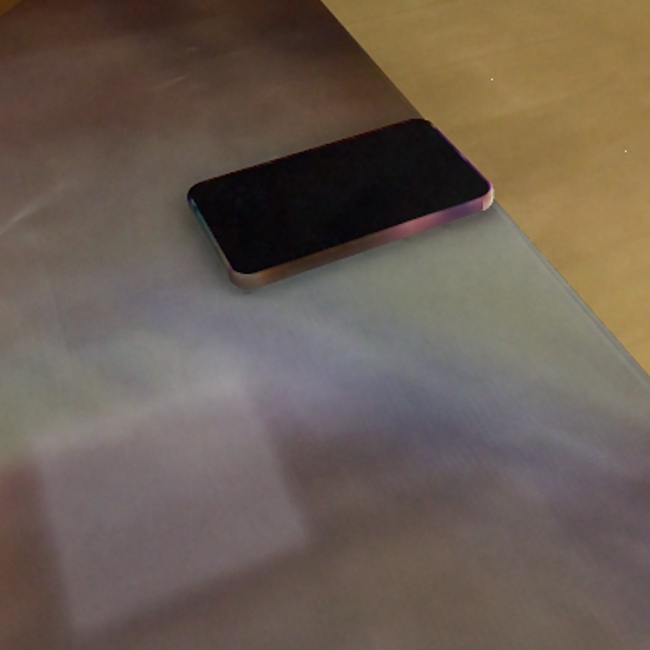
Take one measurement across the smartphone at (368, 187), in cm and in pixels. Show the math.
Real span: about 15.8 cm
Opposite edges: (207, 242), (464, 156)
Apparent span = sqrt((464 - 207)^2 + (242 - 156)^2) = 271 px
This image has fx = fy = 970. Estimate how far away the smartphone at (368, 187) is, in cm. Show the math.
Depth = focal length * real span / apparent span = 970 * 15.8 / 271 = 56.6 cm
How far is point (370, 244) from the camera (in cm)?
51.7
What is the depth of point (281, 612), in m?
0.367
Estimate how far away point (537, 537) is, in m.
0.389
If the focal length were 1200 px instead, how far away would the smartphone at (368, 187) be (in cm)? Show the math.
Depth = focal length * real span / apparent span = 1200 * 15.8 / 271 = 70.0 cm
